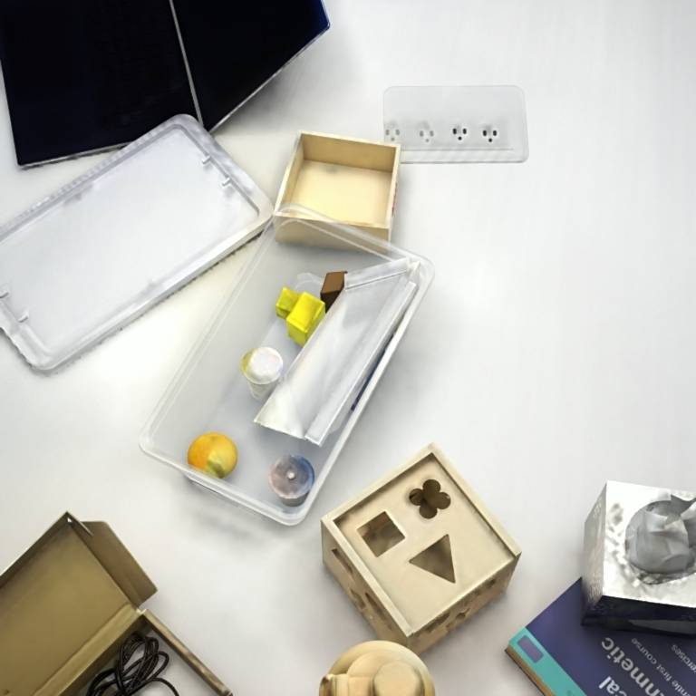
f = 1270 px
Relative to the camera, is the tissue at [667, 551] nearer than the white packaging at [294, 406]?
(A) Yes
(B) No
A
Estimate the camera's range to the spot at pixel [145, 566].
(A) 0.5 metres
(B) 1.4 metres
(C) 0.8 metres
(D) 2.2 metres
B
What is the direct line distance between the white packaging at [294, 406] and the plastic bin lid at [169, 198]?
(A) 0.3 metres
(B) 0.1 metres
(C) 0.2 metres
A
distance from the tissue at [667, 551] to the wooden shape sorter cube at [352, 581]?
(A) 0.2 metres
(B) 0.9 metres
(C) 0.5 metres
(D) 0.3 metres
D
